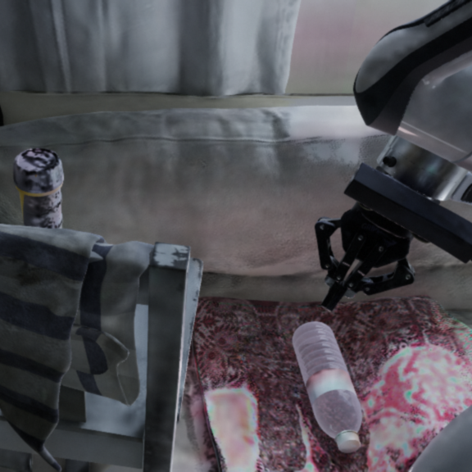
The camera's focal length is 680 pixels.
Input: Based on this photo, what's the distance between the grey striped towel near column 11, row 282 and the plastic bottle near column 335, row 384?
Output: About 536 mm, straight-line.
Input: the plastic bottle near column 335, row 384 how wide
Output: Something like 61 mm.
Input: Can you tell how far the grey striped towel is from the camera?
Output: The grey striped towel sits about 535 mm away.
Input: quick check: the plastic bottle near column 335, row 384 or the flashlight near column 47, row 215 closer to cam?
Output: The closer one is the flashlight.
